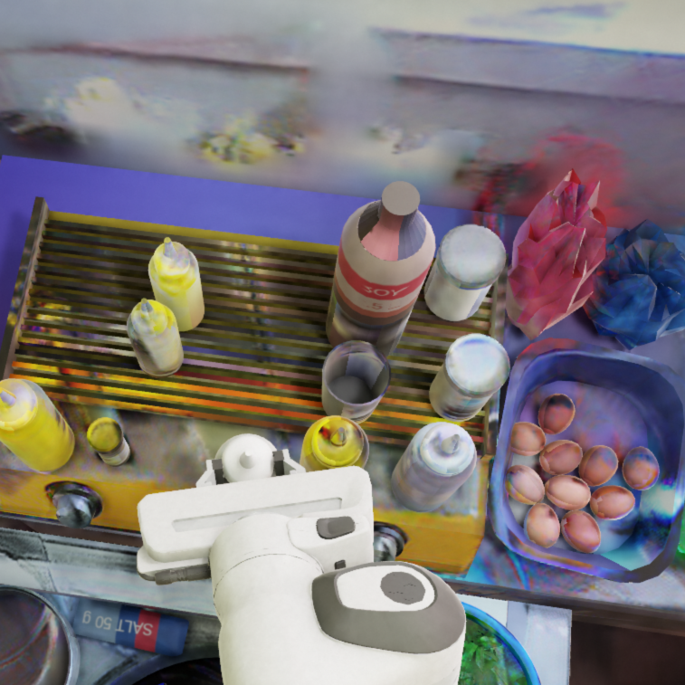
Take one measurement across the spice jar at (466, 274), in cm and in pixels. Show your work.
Physical size ≈ 6.7 cm
Edges: (436, 259), (491, 286)
Apparent size = √((491 − 436)² + (286 − 259)²) = 61 px
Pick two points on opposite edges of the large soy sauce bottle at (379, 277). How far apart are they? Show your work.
Physical size ≈ 8.5 cm
Edges: (334, 270), (421, 285)
Apparent size = √((421 − 334)² + (285 − 270)²) = 88 px
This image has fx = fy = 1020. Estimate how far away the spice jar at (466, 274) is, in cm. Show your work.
Distance = focal length × physical size ÷ apparent size = 1020 × 6.7 ÷ 61 = 112.0 cm
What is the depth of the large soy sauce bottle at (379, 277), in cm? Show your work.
Distance = focal length × physical size ÷ apparent size = 1020 × 8.5 ÷ 88 = 98.5 cm
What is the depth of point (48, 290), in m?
1.187
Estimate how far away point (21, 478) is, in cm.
114.3
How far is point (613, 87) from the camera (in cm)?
105.4
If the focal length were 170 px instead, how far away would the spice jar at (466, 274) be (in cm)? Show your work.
Distance = focal length × physical size ÷ apparent size = 170 × 6.7 ÷ 61 = 18.7 cm
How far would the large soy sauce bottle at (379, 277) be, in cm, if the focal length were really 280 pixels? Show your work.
Distance = focal length × physical size ÷ apparent size = 280 × 8.5 ÷ 88 = 27.0 cm
